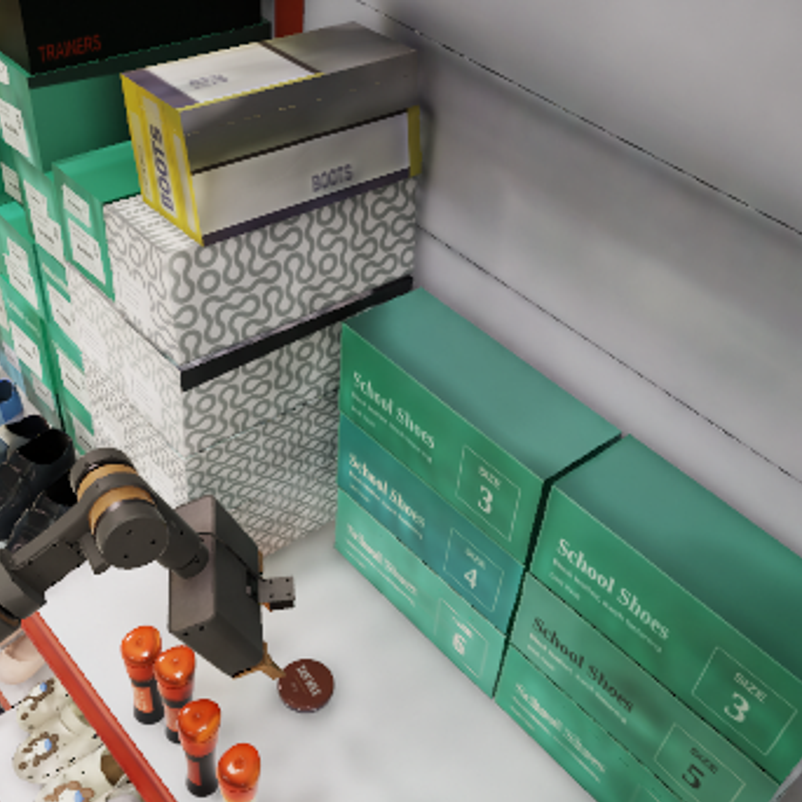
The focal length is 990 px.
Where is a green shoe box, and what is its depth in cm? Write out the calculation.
Position in the image: (662, 737)
Endpoints: (516, 648), (787, 787)
Apparent span = √((787 - 516)² + (787 - 648)²) = 305 px
True span ≈ 31.1 cm
Distance = focal length · true span / apparent span = 990 · 31.1 / 305 = 100.9 cm
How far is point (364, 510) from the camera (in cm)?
120.8
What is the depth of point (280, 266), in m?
0.995
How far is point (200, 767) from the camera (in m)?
1.012
